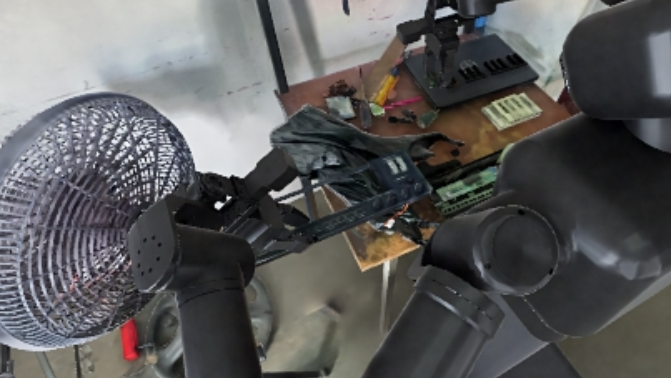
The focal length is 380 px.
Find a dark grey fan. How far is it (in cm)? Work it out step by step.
Position in the image: (64, 293)
Opposite edges: (25, 349), (109, 91)
Size in pixels = √((109 - 25)² + (349 - 91)²) = 271 px
Physical size ≈ 45.5 cm
Depth = focal length · physical size / size in pixels = 380 · 45.5 / 271 = 63.8 cm
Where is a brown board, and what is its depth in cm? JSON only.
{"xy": [395, 45], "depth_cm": 125.4}
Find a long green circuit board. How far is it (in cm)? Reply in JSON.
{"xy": [492, 172], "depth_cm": 92.9}
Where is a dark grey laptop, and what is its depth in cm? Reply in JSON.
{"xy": [525, 75], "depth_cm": 113.3}
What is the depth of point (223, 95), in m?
1.225
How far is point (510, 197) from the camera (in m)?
0.409
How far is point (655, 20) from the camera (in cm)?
32.8
